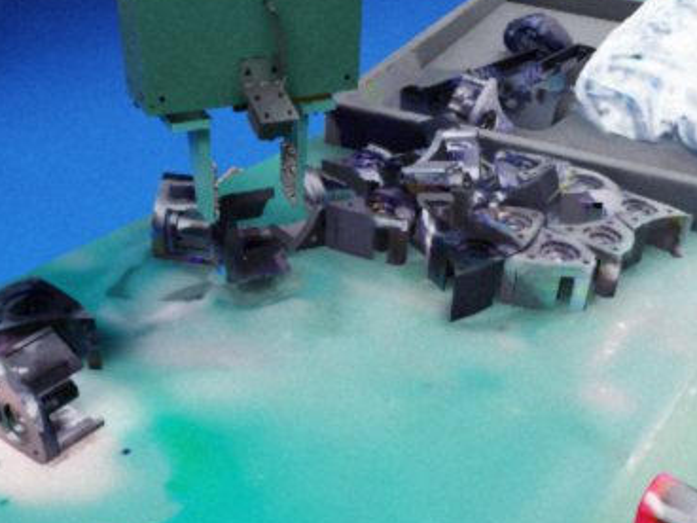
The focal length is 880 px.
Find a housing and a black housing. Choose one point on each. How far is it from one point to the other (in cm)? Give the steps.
Housing: pixel (349, 226), depth ≈ 69.9 cm
Black housing: pixel (226, 243), depth ≈ 64.4 cm
Offset across the image ≈ 8.6 cm
Depth offset = 69.9 - 64.4 = 5.5 cm
Straight-line distance = √(offset across the image² + depth offset²) = √(8.6² + 5.5²) = 10.2 cm
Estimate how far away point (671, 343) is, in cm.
65.2
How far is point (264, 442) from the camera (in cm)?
52.5
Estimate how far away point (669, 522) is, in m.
0.448
